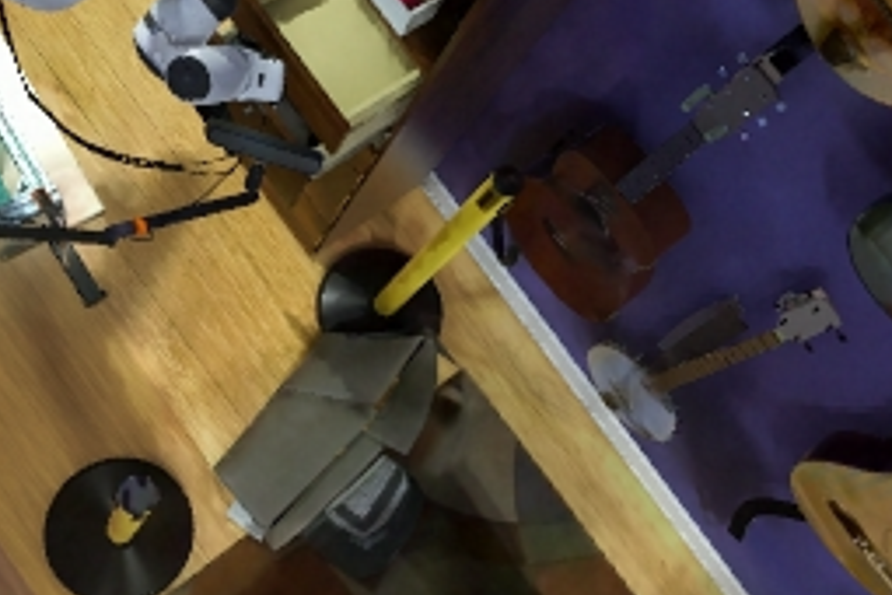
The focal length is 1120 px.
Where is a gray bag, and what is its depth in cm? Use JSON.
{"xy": [323, 418], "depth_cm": 287.5}
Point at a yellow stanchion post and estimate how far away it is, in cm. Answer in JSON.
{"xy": [138, 551], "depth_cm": 270.6}
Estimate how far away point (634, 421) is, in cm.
283.2
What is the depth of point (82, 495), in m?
2.723
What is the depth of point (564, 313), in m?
3.012
